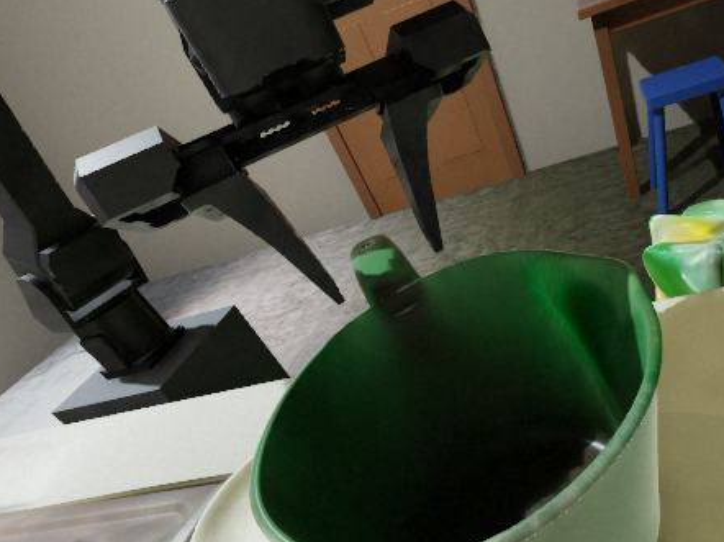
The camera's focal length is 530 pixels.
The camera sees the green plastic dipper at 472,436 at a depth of 269 millimetres.
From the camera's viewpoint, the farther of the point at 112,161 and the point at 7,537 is the point at 7,537.
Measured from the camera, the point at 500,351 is 253 millimetres away.
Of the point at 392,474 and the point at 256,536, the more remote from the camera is the point at 256,536.
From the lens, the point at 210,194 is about 259 millimetres away.
